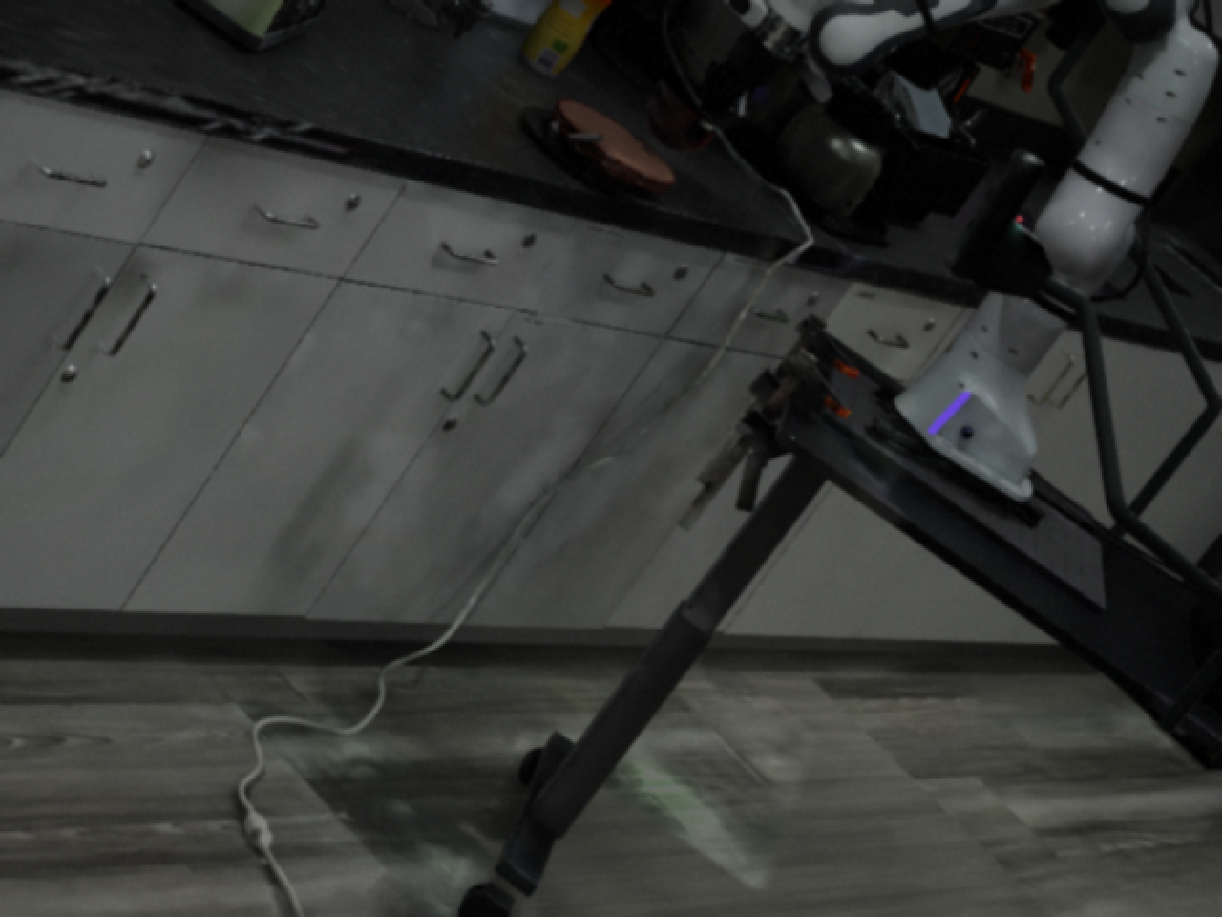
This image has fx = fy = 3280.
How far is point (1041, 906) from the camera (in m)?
5.77
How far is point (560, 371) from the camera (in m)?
4.70
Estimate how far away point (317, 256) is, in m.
4.10
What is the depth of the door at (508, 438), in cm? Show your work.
Actual size ~ 55.1 cm
Opposite edges: (380, 620), (590, 323)
Size in the image = sqrt((590 - 380)**2 + (620 - 323)**2) = 364 px
Depth = focal length * actual size / size in the image = 3280 * 55.1 / 364 = 496.5 cm
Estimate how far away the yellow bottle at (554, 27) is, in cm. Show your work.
Actual size ~ 7.2 cm
Opposite edges: (539, 17), (580, 44)
Size in the image = sqrt((580 - 539)**2 + (44 - 17)**2) = 49 px
Depth = focal length * actual size / size in the image = 3280 * 7.2 / 49 = 482.0 cm
